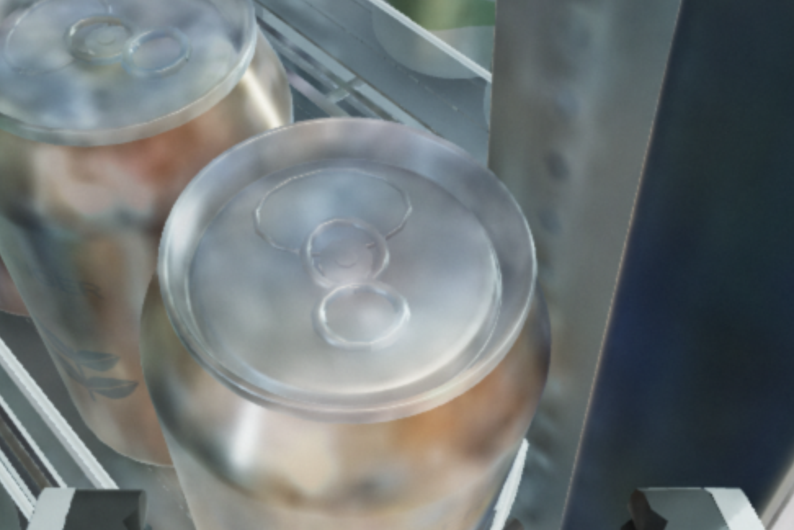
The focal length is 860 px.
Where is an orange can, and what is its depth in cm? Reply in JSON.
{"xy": [378, 457], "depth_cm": 11.4}
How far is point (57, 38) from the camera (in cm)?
15.6
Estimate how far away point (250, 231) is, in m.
0.130
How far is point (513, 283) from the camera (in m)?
0.124
